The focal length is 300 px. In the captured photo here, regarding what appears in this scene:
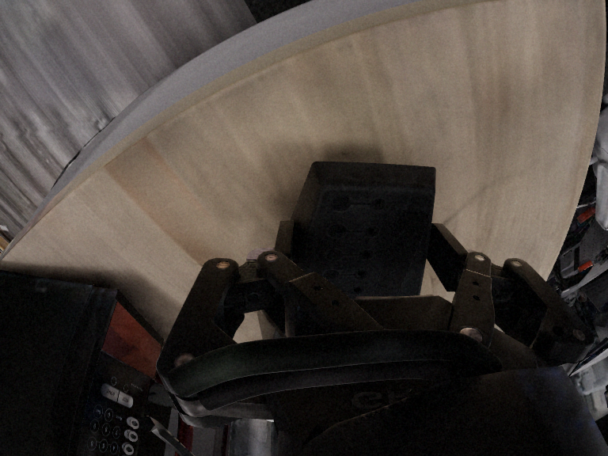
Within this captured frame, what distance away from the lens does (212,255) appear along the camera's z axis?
0.21m

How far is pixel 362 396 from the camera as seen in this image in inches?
2.39

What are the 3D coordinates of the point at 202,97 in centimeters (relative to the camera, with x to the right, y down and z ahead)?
(-5.1, -6.5, 13.2)

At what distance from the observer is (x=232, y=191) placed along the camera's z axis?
0.562 feet

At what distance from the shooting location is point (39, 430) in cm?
11.8

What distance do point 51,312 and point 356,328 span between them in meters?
0.27

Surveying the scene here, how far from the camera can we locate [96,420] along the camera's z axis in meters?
0.15

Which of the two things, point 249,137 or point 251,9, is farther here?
point 251,9

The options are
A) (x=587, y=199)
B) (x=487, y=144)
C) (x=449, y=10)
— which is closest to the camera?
(x=449, y=10)

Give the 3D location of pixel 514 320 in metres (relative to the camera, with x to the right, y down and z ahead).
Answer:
(0.096, 0.042, 0.108)

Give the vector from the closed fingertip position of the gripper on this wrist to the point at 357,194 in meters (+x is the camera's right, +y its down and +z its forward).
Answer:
(-0.010, -0.015, -0.048)

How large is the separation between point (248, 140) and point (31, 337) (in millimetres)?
254

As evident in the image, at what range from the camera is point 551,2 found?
7.9 cm

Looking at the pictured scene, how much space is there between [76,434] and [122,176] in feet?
0.59

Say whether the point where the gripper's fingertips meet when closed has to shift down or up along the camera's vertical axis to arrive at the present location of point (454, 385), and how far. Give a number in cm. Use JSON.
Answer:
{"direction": "down", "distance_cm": 2.4}

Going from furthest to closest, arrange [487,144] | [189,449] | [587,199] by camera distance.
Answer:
[587,199] → [189,449] → [487,144]

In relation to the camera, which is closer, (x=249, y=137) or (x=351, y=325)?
(x=351, y=325)

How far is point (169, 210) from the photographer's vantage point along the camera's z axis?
18.1cm

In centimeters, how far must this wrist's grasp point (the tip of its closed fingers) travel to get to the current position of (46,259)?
30.5

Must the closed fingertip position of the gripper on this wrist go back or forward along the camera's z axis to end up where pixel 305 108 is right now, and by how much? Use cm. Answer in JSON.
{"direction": "back", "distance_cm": 3.4}

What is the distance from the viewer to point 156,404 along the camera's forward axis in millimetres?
252

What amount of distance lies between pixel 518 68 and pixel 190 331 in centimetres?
18.4

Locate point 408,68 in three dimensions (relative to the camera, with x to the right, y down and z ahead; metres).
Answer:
(0.048, -0.074, 0.118)

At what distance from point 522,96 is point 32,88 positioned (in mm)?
1551

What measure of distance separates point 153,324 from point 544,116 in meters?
0.42

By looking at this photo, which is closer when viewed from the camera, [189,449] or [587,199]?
[189,449]

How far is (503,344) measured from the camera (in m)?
0.07
